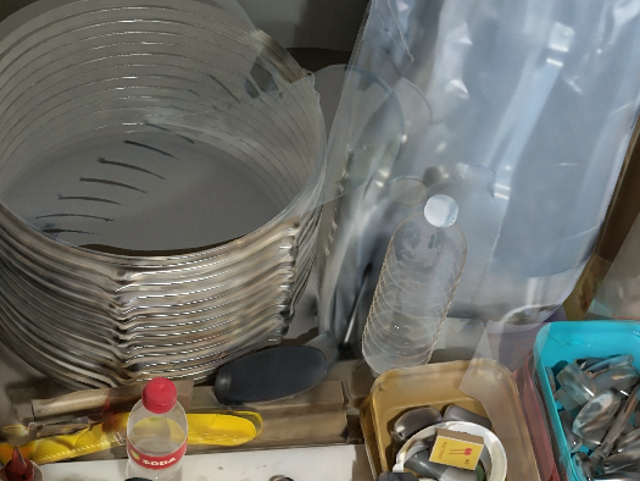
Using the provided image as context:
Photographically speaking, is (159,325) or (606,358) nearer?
(159,325)

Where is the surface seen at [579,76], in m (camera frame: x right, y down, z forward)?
(0.241, -0.152, 1.175)

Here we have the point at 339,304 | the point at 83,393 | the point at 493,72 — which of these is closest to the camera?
the point at 493,72

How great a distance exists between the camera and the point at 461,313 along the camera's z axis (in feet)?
4.706

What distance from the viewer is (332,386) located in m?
1.352

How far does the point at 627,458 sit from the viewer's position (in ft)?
4.105

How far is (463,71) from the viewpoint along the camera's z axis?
3.927ft

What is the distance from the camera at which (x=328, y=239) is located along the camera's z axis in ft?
4.753

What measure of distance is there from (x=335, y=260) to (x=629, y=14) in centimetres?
45.2

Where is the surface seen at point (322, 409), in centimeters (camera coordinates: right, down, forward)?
(0.3, 18.1, 135.2)

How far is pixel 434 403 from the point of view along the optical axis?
1.339 m

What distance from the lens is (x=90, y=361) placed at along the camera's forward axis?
4.299 feet

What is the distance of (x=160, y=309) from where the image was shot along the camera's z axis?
1.226m

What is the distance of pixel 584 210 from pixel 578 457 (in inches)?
10.49

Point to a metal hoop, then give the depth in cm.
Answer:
[215, 308], 124.9 cm

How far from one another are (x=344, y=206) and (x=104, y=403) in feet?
1.122

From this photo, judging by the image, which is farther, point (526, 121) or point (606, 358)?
point (606, 358)

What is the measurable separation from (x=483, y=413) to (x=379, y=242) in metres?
0.214

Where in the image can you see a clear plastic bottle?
(415, 310)
